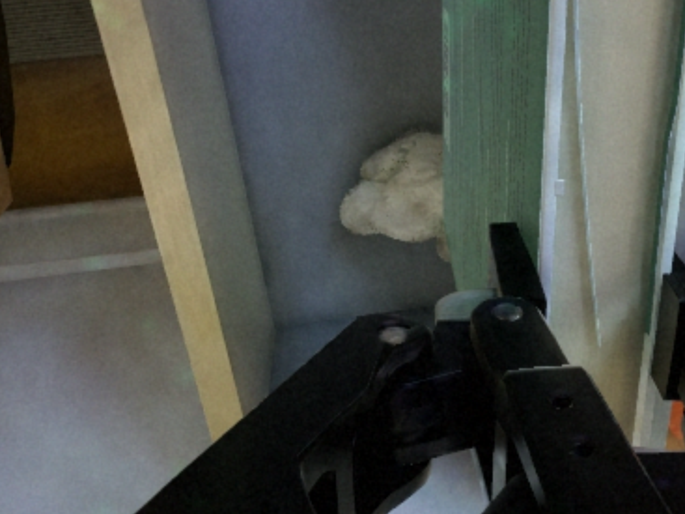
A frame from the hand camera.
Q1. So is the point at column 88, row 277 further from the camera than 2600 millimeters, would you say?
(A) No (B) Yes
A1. A

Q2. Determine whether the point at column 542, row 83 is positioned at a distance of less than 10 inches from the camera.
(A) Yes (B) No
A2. A

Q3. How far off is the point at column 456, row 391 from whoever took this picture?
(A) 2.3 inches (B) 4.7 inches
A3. B

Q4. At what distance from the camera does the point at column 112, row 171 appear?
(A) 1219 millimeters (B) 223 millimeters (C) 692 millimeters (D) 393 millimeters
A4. A

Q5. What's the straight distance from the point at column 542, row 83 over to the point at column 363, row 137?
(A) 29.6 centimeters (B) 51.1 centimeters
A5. B

